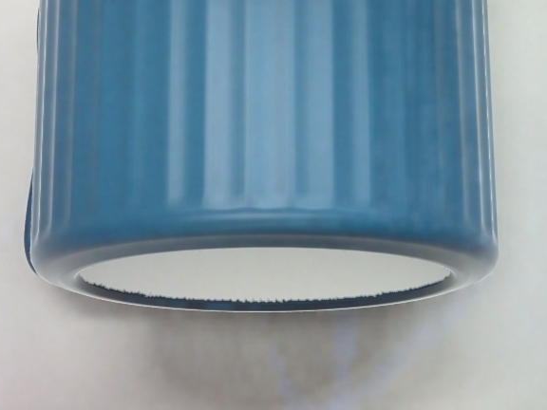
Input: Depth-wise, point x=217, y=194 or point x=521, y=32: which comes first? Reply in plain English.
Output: In this photo, of point x=217, y=194 and point x=521, y=32, the one closer to the camera is point x=217, y=194.
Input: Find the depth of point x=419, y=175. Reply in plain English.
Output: From the viewpoint of this photo, point x=419, y=175 is 4.5 inches away.
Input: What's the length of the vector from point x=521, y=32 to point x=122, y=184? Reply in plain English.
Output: The real-world distance between point x=521, y=32 and point x=122, y=184 is approximately 4.2 inches.
